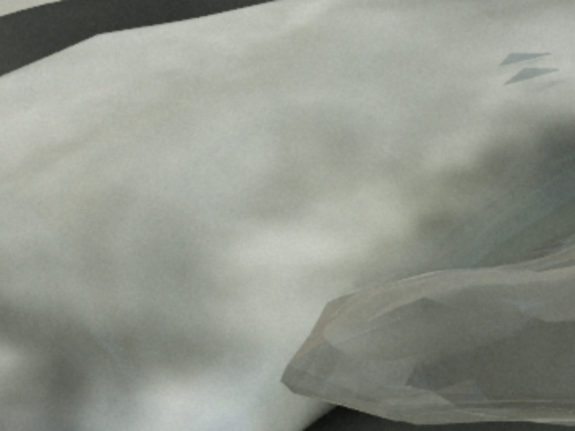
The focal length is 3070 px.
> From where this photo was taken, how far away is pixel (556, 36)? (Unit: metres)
0.323 m
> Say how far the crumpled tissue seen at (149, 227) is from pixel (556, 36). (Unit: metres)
0.052 m
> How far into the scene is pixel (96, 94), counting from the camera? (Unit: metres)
0.321 m
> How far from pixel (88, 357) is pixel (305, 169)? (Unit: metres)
0.034 m
